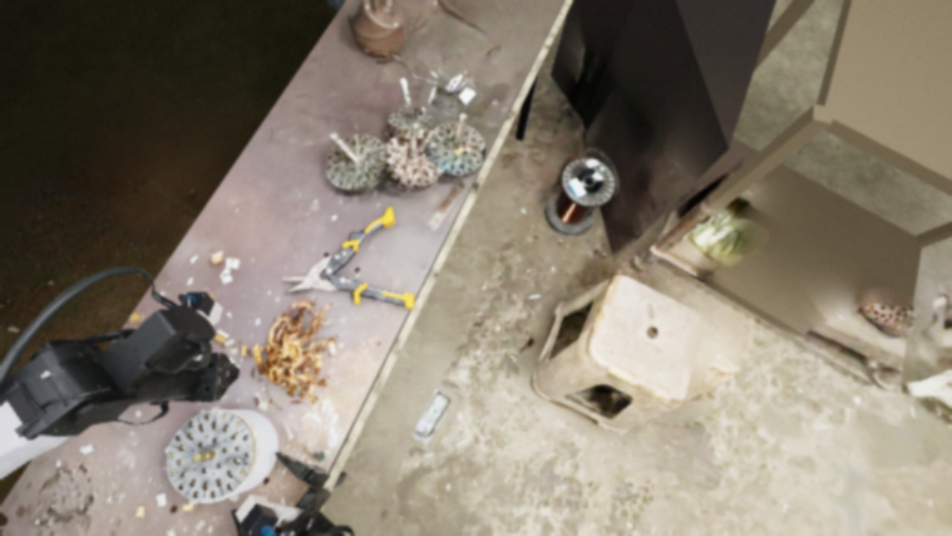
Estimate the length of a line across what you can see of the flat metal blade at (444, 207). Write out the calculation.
True size ≈ 11.4 cm
Edges: (429, 227), (463, 184)
Size in the image = sqrt((463 - 429)^2 + (227 - 184)^2) = 55 px
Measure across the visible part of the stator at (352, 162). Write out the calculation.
True size ≈ 10.4 cm
Edges: (325, 161), (376, 163)
Size in the image = sqrt((376 - 325)^2 + (163 - 161)^2) = 51 px
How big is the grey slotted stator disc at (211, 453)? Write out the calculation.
True size ≈ 12.6 cm
Edges: (211, 410), (211, 499)
Size in the image = 499 - 410 = 89 px
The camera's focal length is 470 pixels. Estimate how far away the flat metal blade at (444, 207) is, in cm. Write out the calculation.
Distance = focal length * true size / size in the image = 470 * 11.4 / 55 = 97.4 cm
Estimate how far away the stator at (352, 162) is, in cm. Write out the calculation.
Distance = focal length * true size / size in the image = 470 * 10.4 / 51 = 95.8 cm
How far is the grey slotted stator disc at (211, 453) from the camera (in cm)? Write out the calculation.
Distance = focal length * true size / size in the image = 470 * 12.6 / 89 = 66.5 cm
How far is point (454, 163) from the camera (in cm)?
92.0
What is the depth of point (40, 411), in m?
0.45
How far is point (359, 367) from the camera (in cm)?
84.6
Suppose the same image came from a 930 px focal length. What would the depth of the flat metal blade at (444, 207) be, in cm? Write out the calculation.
Distance = focal length * true size / size in the image = 930 * 11.4 / 55 = 192.8 cm
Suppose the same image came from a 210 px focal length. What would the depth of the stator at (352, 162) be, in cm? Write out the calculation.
Distance = focal length * true size / size in the image = 210 * 10.4 / 51 = 42.8 cm
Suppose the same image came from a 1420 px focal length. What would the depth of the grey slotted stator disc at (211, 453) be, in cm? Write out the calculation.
Distance = focal length * true size / size in the image = 1420 * 12.6 / 89 = 201.0 cm
